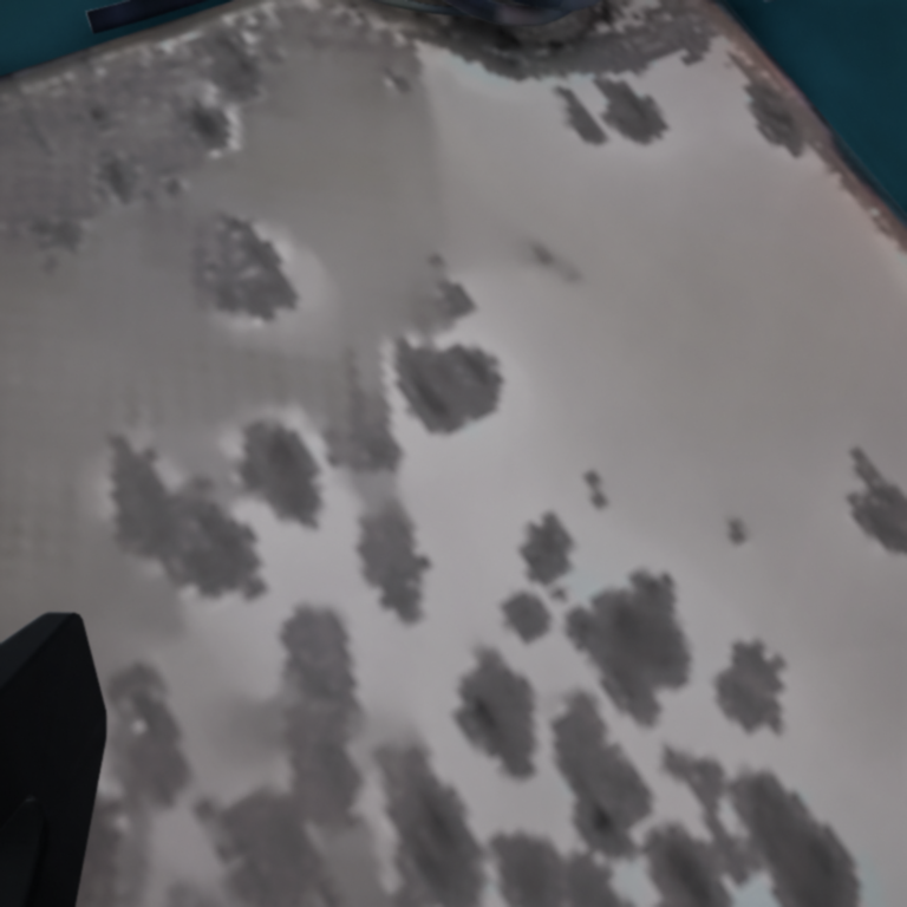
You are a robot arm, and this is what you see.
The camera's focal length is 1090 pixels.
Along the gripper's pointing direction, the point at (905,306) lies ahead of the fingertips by 126 millimeters.
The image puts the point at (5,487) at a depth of 167 millimeters.
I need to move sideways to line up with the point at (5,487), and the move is 73 millimeters left.
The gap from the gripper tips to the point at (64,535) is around 97 millimeters.
